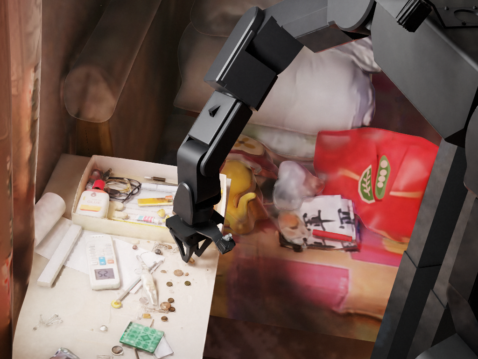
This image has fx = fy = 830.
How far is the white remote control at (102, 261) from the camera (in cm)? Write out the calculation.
True size ≈ 5.6 cm
Opposite edges: (87, 263), (116, 260)
Size in the image = sqrt((116 - 87)^2 + (263 - 260)^2) = 29 px
Distance = focal length * true size / size in the image = 830 * 5.6 / 29 = 160.3 cm
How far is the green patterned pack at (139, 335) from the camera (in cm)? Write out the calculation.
True size ≈ 6.7 cm
Opposite edges: (124, 331), (159, 342)
Size in the image = sqrt((159 - 124)^2 + (342 - 331)^2) = 37 px
Distance = focal length * true size / size in the image = 830 * 6.7 / 37 = 150.3 cm
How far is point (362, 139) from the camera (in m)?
2.353
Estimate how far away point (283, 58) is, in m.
1.524
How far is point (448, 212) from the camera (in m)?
1.302
